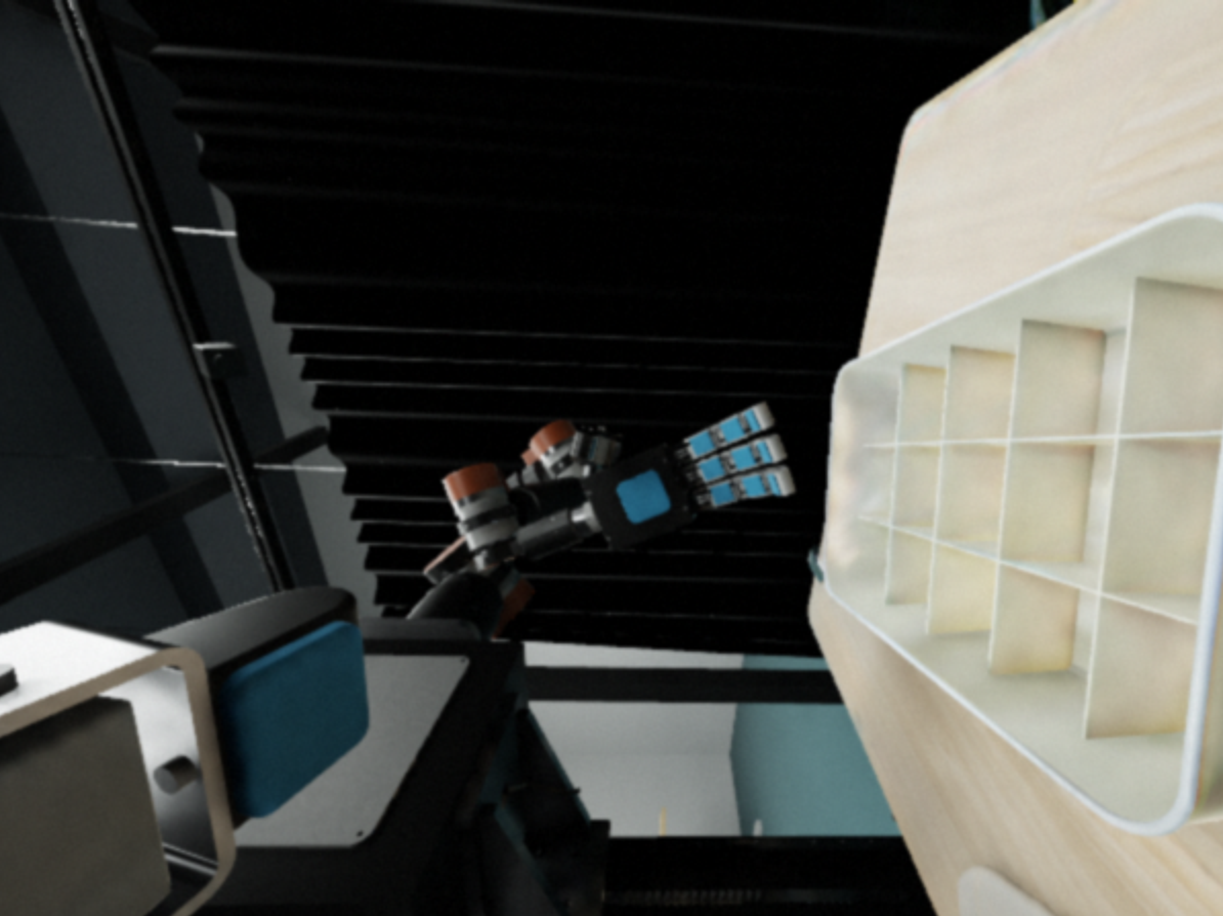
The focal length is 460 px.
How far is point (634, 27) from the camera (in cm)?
107.4
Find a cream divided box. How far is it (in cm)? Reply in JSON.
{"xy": [1121, 525], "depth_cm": 18.7}
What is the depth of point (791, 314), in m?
1.54
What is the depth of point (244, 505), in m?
1.29
